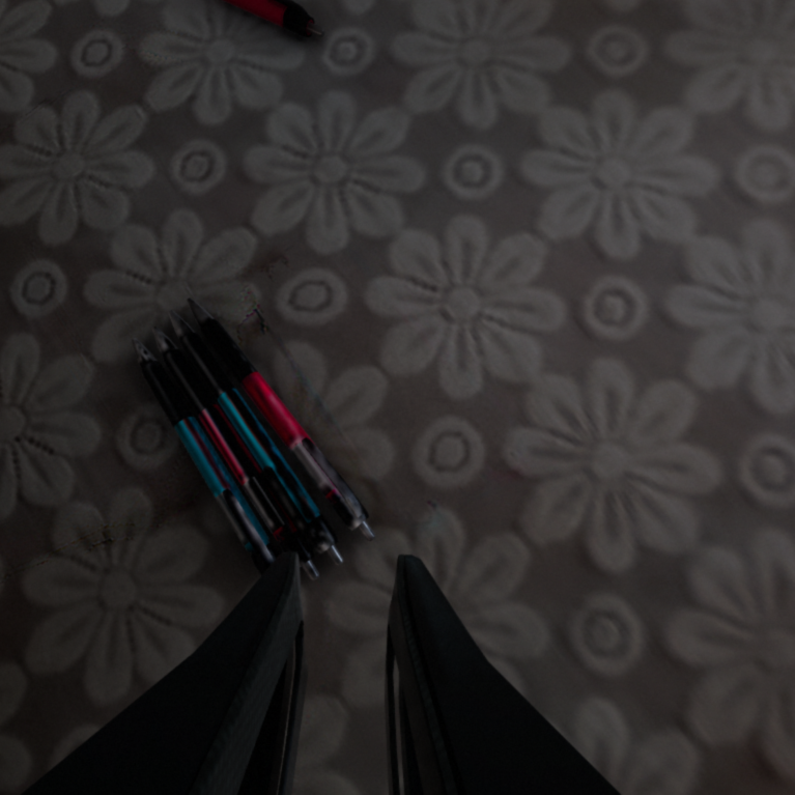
How far the fingers are from the red pen near <266, 495>?
I'd put it at 130 mm.

How far is the spot at pixel <25, 43> from the fingertips, broken down into sideways, up-down and forward-back?
Roughly 187 mm to the left, 131 mm up and 273 mm forward.

If we only count the gripper's forward direction, how far is the teal pen near <226, 490> from the fingertips?
Close to 109 mm.

